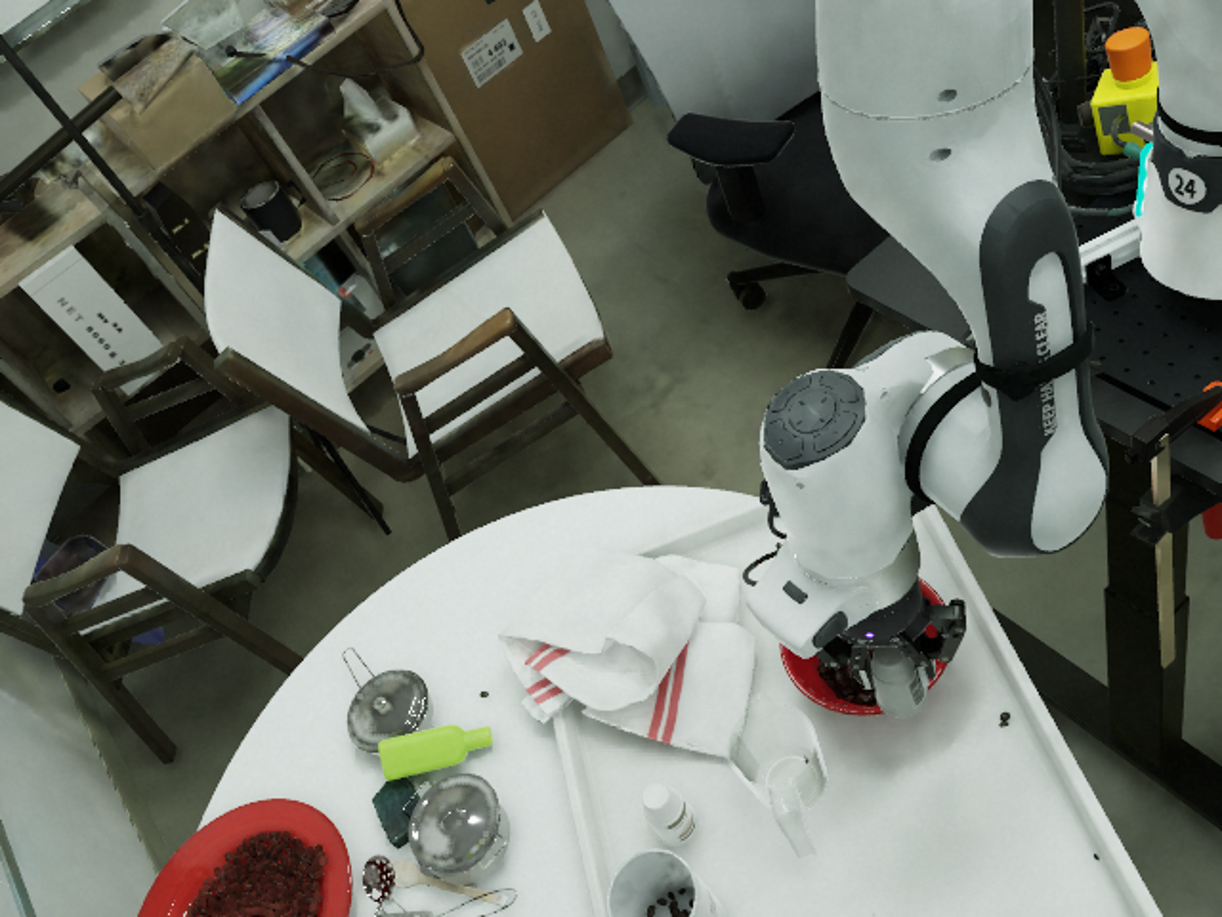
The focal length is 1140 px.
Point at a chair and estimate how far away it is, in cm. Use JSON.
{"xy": [531, 341], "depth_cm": 188.4}
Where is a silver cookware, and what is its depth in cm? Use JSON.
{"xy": [463, 828], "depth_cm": 113.3}
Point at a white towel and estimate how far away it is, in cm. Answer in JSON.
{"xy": [598, 608], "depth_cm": 121.7}
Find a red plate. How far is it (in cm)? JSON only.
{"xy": [266, 818], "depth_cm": 124.8}
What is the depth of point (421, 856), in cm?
113.0
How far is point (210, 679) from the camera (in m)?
2.446
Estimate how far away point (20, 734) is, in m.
2.008
